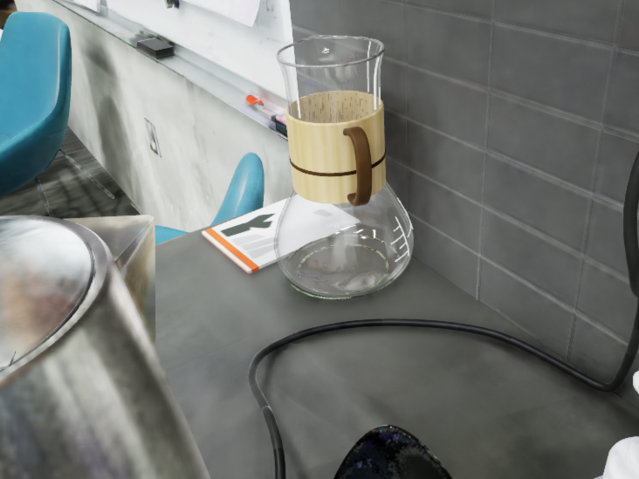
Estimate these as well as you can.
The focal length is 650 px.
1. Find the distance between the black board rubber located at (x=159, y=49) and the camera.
~149.0 cm
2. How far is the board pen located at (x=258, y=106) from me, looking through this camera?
~113.5 cm
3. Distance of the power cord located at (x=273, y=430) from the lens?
~40.5 cm
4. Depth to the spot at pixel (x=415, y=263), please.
~63.7 cm
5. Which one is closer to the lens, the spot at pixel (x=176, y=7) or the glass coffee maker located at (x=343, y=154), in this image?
the glass coffee maker located at (x=343, y=154)
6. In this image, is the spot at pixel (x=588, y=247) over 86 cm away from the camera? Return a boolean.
false
